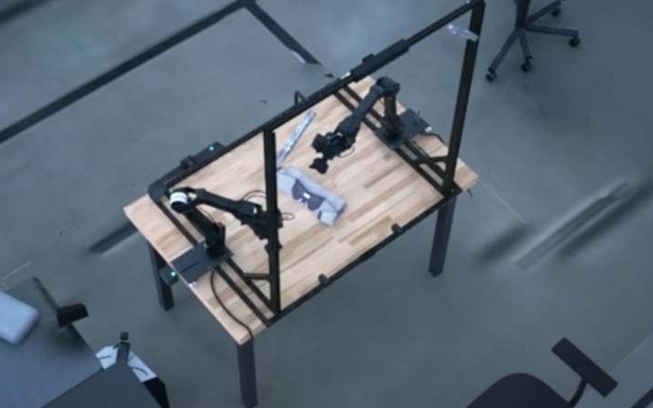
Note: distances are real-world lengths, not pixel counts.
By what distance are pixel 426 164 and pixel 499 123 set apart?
1.235 meters

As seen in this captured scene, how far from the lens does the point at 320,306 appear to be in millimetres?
5067

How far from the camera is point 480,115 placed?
5.748 m

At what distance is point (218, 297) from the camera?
4208 millimetres

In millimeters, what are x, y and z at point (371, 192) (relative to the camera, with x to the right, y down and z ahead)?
(182, -46, 4520)

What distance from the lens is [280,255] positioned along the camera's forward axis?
4.333 m

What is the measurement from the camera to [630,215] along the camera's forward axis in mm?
5395

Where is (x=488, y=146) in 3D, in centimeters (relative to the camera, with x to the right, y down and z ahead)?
(81.2, -28.8, 562.9)

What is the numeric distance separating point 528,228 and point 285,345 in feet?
4.315

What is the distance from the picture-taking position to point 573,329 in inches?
197.70

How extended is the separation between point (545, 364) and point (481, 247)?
2.141ft

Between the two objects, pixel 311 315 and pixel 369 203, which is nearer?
pixel 369 203

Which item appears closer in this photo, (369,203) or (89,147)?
(369,203)

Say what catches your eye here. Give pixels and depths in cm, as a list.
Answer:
- folded garment (320,197): 444.2 cm

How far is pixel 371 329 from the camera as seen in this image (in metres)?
5.002

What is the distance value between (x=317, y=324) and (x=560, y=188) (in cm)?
141.7

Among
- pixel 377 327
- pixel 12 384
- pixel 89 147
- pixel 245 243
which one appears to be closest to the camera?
pixel 12 384

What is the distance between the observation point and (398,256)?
5.232 m
